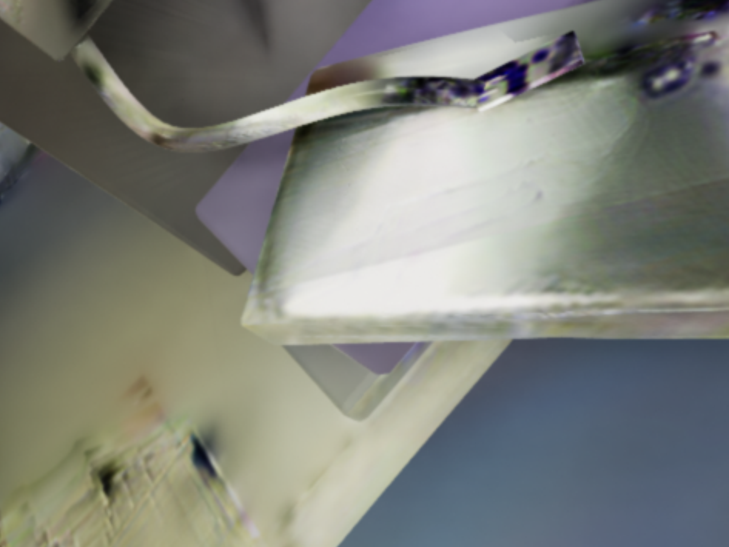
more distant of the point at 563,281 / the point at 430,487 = The point at 430,487.
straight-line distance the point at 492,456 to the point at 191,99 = 21.7 centimetres.
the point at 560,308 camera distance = 24.4 centimetres.
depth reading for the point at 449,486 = 34.0 centimetres.
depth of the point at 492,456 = 33.6 centimetres.
